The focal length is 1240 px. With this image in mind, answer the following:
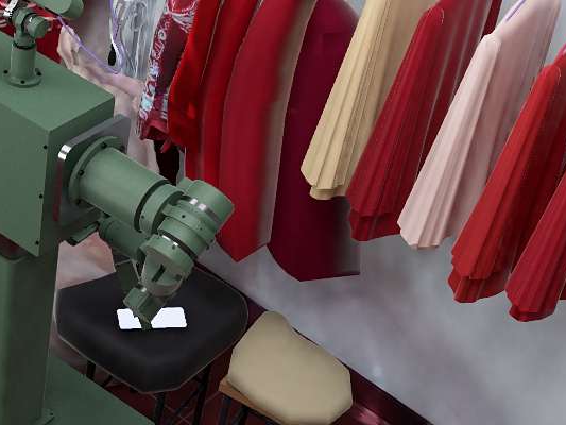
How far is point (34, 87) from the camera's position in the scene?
2.23 metres

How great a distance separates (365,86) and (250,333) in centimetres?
75.7

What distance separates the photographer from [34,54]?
221.6cm

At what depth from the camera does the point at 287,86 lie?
8.950 feet

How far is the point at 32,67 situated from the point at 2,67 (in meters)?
0.07

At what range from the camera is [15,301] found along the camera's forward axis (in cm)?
246.5

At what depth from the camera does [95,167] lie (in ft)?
7.20

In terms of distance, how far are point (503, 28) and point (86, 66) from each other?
1194mm

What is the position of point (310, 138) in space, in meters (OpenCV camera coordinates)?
(0.063, -0.170, 2.852)

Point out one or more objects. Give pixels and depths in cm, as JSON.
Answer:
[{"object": "red patterned garment", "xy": [171, 16], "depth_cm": 269.8}, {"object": "black stool", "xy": [139, 351], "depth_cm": 285.2}, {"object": "seat cushion", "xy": [311, 378], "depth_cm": 289.0}]

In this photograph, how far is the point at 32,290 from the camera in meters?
2.50

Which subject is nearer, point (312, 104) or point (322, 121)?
point (322, 121)

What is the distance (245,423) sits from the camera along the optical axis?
10.497 ft

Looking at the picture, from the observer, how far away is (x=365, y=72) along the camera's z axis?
2.51 m

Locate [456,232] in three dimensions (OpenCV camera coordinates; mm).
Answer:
(367, 42, 2630)

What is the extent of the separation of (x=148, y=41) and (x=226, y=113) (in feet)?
1.69

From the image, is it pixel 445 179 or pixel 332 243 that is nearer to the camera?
pixel 445 179

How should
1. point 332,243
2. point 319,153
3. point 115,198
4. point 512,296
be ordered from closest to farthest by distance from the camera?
point 115,198
point 512,296
point 319,153
point 332,243
